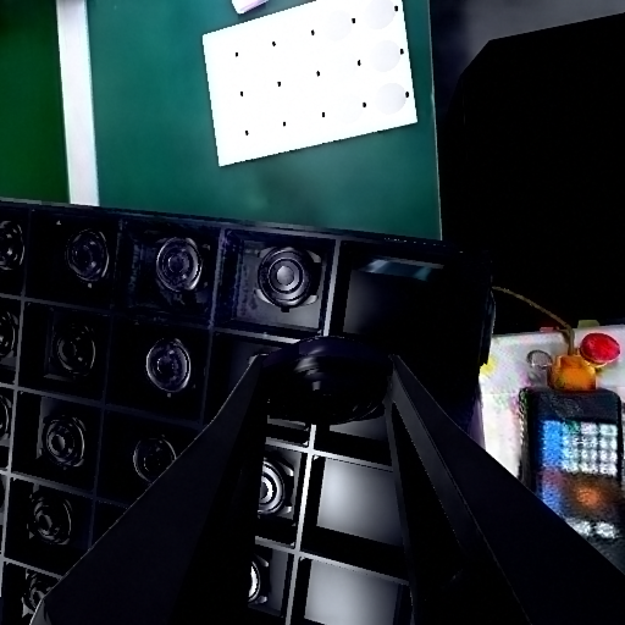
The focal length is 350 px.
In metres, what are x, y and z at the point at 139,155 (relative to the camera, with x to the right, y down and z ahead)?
(-0.218, -0.198, 0.442)

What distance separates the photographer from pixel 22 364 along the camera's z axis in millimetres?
247

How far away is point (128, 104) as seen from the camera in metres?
0.443

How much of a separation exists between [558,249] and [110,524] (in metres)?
0.861

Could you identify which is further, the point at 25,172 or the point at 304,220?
the point at 25,172

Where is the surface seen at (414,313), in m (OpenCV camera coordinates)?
(0.061, 0.000, 0.211)

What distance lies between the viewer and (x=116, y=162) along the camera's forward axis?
0.449 meters

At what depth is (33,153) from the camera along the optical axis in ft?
1.553

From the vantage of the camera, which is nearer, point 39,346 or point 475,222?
point 39,346

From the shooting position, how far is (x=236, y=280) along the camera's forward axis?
23.0cm

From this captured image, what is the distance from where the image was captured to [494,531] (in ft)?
0.185

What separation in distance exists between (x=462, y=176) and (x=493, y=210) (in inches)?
4.57

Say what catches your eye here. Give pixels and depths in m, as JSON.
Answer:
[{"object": "white board", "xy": [359, 44], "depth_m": 0.384}, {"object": "black round watch case", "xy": [183, 254], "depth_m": 0.224}]

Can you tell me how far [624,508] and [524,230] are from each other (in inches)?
22.39

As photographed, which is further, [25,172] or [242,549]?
[25,172]

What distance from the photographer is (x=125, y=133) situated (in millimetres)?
445

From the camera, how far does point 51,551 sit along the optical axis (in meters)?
0.261

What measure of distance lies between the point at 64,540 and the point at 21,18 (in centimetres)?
63.6
